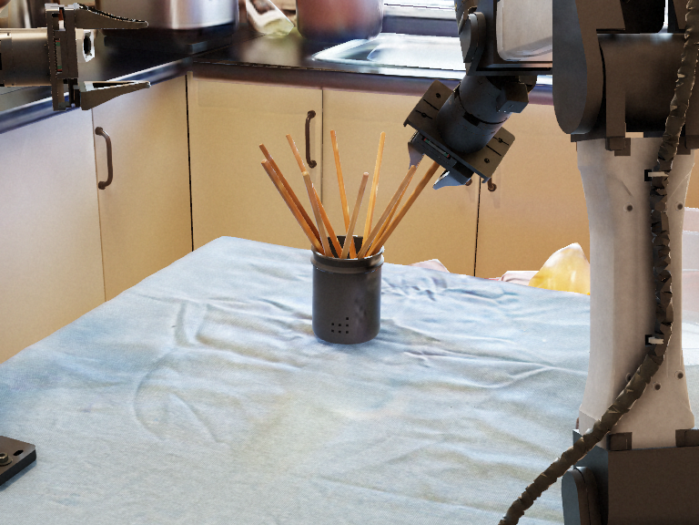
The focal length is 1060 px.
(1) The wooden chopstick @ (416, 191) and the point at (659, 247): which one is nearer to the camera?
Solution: point at (659, 247)
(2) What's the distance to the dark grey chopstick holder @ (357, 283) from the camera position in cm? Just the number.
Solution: 114.3
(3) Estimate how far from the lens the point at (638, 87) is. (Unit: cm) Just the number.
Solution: 64.4
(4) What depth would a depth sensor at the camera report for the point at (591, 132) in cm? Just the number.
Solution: 66.7
